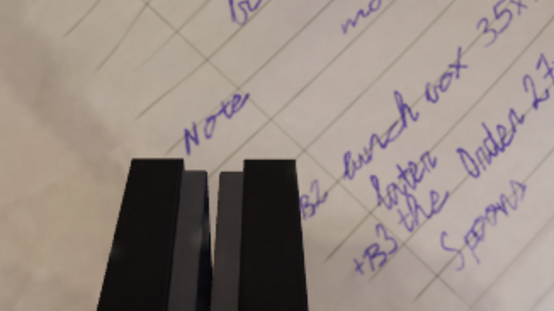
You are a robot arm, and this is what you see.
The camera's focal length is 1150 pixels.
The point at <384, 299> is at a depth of 6.8 inches.
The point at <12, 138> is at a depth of 6.8 inches.
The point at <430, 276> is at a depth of 6.8 inches.
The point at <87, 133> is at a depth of 6.8 inches.
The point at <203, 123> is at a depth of 6.9 inches.
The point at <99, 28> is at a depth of 7.0 inches.
